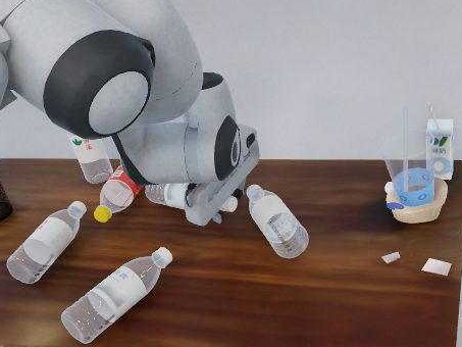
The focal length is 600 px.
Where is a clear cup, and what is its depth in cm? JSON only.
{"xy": [404, 167], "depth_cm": 101.3}
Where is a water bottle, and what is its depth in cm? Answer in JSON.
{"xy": [121, 289], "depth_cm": 96.7}
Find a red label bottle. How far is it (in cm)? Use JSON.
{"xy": [123, 191], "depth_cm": 123.5}
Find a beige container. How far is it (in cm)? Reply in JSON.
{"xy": [435, 207], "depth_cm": 104.5}
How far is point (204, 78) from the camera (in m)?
0.950
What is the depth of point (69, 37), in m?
0.509
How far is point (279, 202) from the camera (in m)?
1.093
